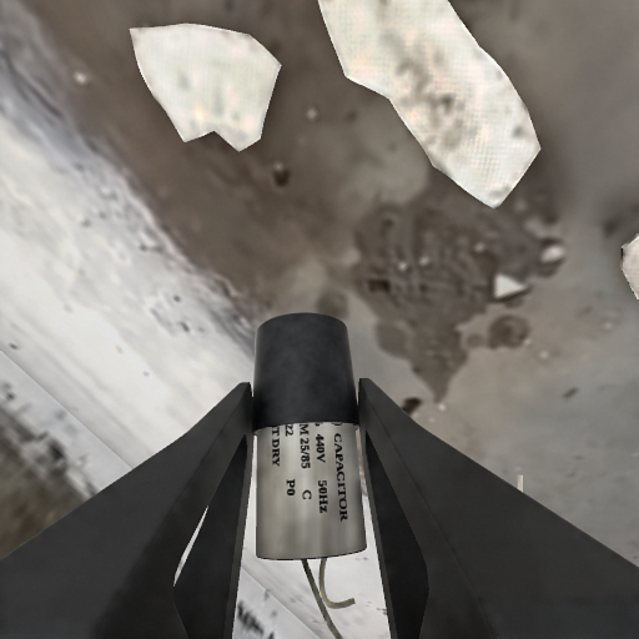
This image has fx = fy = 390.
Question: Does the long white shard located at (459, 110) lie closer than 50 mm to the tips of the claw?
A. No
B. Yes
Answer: A

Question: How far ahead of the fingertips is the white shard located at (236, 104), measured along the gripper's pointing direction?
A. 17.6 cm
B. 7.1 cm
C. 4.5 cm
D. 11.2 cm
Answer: C

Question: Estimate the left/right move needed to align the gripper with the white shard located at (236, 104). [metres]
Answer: 0.019 m to the left.

